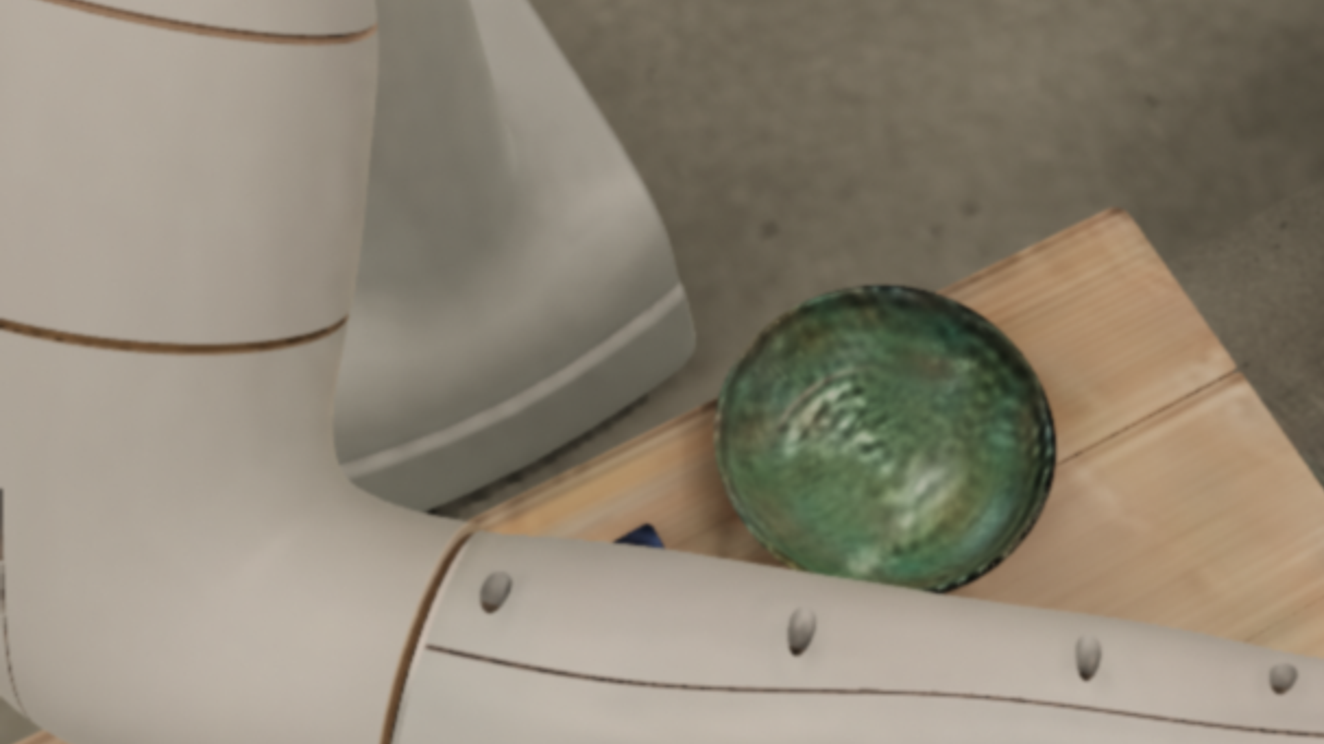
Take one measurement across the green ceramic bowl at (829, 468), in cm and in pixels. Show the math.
Physical span ≈ 20.6 cm
Edges: (715, 407), (1055, 461)
Span in pixels = √((1055 − 715)² + (461 − 407)²) = 344 px
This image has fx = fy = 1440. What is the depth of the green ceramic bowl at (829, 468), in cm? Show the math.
Distance from the camera = focal length × physical span / span in pixels = 1440 × 20.6 / 344 = 86.2 cm
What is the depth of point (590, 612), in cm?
37.1
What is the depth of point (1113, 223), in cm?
97.1
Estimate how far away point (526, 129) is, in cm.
112.5
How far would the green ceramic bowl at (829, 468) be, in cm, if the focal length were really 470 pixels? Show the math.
Distance from the camera = focal length × physical span / span in pixels = 470 × 20.6 / 344 = 28.1 cm
